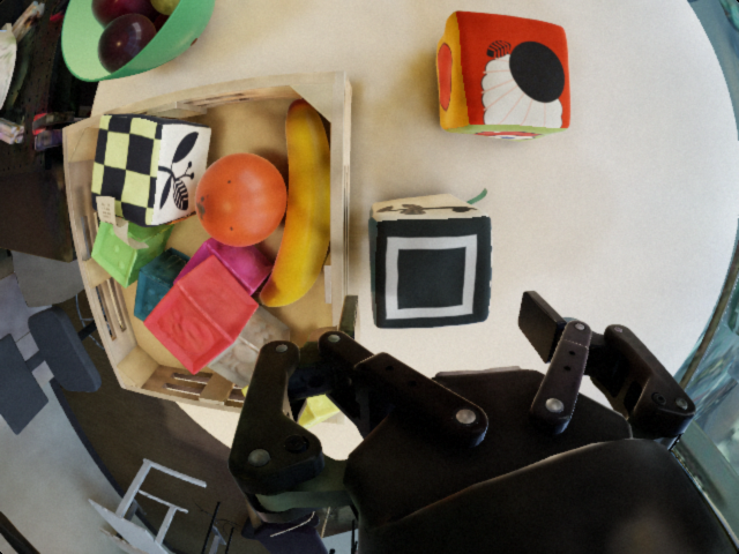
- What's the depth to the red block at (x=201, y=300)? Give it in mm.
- 187 mm.
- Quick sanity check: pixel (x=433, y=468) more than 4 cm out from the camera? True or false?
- True.
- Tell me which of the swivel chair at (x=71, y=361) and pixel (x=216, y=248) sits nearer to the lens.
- Pixel (x=216, y=248).
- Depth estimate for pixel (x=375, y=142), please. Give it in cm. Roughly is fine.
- 24 cm.
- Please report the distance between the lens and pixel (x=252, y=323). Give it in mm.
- 262 mm.
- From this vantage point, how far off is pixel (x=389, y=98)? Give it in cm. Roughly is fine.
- 23 cm.
